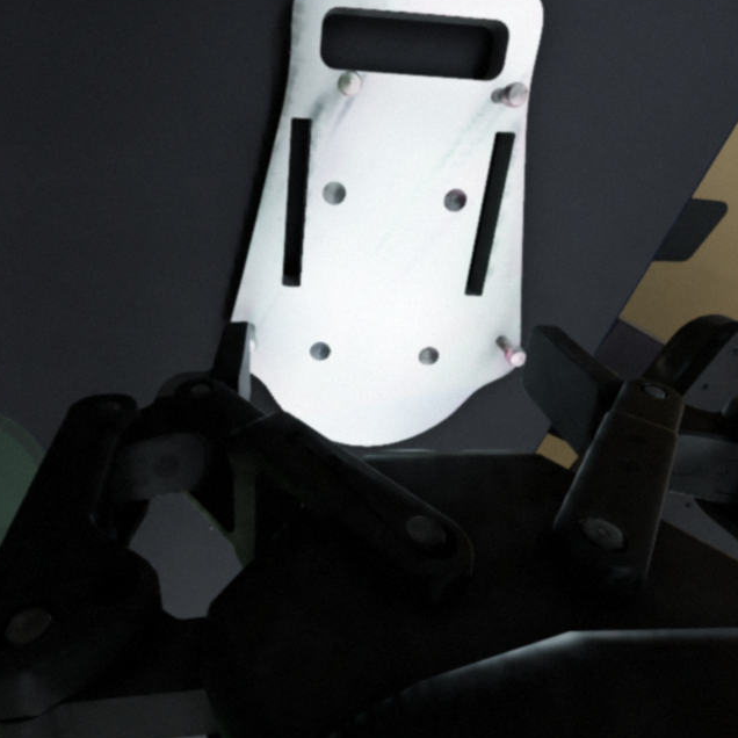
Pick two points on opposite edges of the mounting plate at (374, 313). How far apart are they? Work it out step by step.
True span ≈ 15.1 cm
Opposite edges: (261, 198), (523, 212)
Span in pixels = sqrt((523 - 261)^2 + (212 - 198)^2) = 262 px
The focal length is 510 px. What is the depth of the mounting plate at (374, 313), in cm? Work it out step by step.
Distance = focal length * true span / span in pixels = 510 * 15.1 / 262 = 29.4 cm
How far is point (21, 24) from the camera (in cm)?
27.1
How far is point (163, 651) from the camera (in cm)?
6.6
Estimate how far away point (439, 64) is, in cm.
28.5
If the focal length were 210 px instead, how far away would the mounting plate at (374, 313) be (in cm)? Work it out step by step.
Distance = focal length * true span / span in pixels = 210 * 15.1 / 262 = 12.1 cm
